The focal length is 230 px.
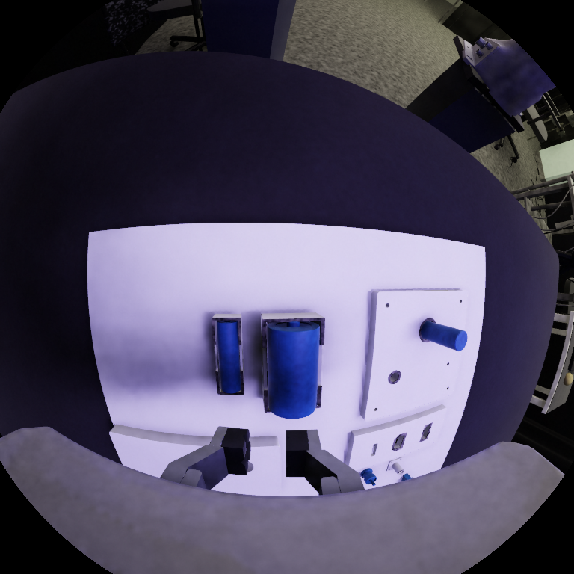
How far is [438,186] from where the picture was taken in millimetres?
184

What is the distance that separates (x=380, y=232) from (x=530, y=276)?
12.86 inches

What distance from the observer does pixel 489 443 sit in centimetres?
23.8

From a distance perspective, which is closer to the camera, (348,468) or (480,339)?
(348,468)

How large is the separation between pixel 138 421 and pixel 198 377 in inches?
3.12

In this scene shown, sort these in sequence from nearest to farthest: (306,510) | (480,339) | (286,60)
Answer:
(306,510) → (480,339) → (286,60)

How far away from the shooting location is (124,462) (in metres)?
0.13

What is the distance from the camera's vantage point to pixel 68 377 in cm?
13.9

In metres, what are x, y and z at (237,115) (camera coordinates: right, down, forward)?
(-0.041, -0.143, 0.152)

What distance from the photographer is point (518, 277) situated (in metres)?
0.22

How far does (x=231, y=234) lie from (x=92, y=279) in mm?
119

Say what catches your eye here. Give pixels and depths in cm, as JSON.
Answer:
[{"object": "blue rod", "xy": [436, 334], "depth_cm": 15.1}, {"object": "thick blue battery", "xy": [297, 354], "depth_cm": 12.8}]

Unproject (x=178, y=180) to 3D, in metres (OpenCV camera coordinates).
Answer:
(-0.083, -0.081, 0.150)

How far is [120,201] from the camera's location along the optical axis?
5.62 inches

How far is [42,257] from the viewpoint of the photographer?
130 mm

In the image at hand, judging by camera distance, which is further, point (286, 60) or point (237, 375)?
point (286, 60)

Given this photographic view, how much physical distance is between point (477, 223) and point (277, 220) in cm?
23.0

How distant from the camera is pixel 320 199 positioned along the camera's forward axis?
0.17 metres
